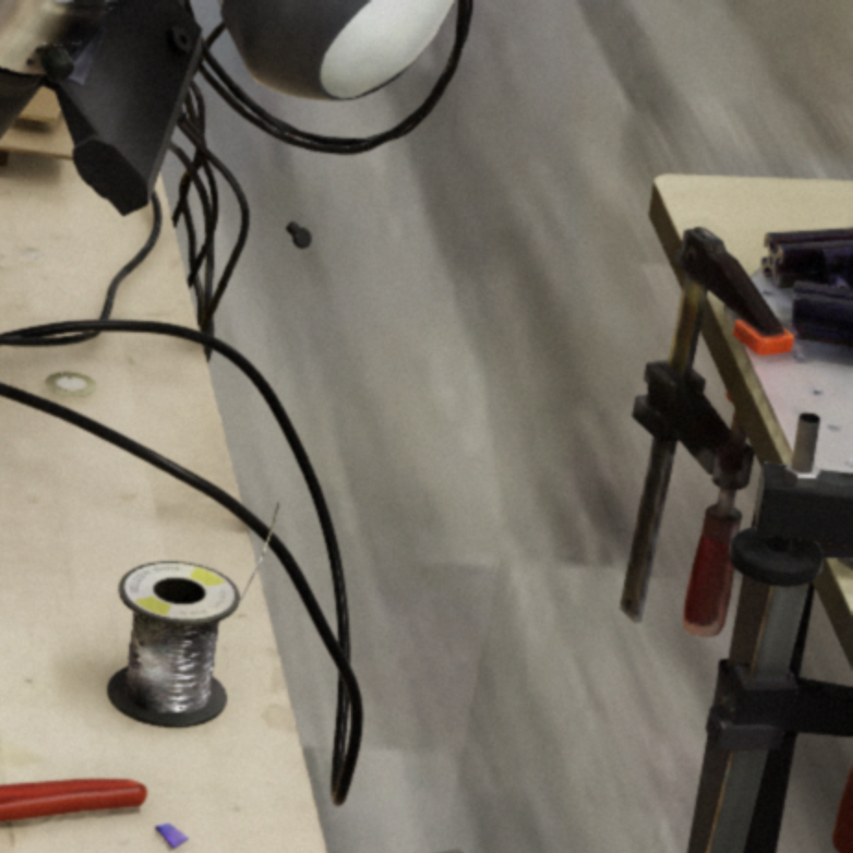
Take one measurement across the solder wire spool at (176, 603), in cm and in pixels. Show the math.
True size ≈ 5.1 cm
Edges: (118, 588), (226, 617)
Size in the image = √((226 − 118)² + (617 − 588)²) = 112 px
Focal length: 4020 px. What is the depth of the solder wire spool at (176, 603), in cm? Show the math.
Depth = focal length × true size ÷ size in the image = 4020 × 5.1 ÷ 112 = 183.1 cm
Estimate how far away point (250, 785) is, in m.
1.774
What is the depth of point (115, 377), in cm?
211.2
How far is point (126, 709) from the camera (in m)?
1.815
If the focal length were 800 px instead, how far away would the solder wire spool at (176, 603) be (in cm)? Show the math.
Depth = focal length × true size ÷ size in the image = 800 × 5.1 ÷ 112 = 36.4 cm
